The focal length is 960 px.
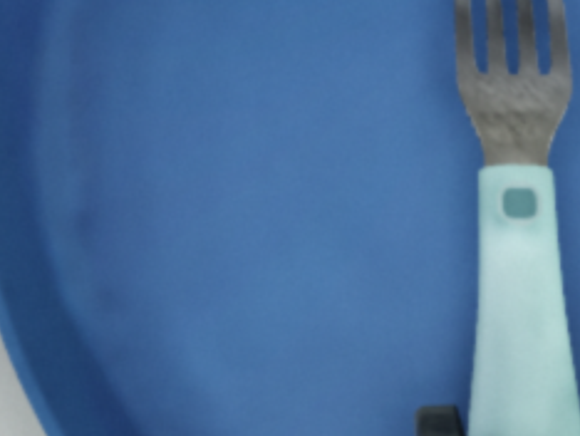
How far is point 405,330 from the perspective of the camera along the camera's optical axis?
0.181 metres

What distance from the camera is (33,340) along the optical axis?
17.0 centimetres

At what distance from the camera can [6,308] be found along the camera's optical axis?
0.169 metres

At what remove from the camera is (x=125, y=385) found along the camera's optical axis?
18.2 centimetres

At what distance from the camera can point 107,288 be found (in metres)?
0.188

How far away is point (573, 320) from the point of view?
7.00 inches

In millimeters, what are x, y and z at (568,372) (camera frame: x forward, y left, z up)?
(170, -51, -28)

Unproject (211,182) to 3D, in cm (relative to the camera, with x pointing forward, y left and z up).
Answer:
(19.1, 1.5, 0.7)

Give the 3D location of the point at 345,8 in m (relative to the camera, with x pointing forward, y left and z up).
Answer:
(0.197, -0.012, 0.043)

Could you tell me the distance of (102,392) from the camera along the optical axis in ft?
0.585

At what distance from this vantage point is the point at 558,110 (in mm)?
182

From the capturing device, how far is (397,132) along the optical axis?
190mm
